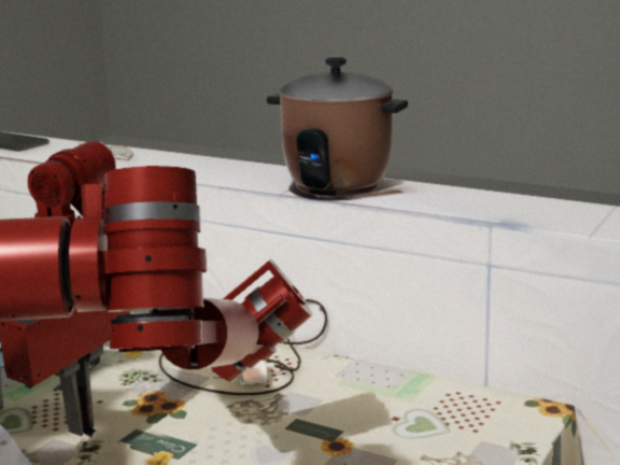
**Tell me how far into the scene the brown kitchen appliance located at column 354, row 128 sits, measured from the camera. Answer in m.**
1.40 m

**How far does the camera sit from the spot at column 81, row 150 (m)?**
1.12 m

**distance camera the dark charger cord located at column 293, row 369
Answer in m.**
1.44 m

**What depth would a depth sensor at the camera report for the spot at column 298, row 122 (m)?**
1.41 m

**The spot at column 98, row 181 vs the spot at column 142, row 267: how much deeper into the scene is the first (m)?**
0.36 m

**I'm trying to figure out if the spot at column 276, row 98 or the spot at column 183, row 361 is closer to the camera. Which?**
the spot at column 183, row 361

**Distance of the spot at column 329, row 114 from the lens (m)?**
1.39 m

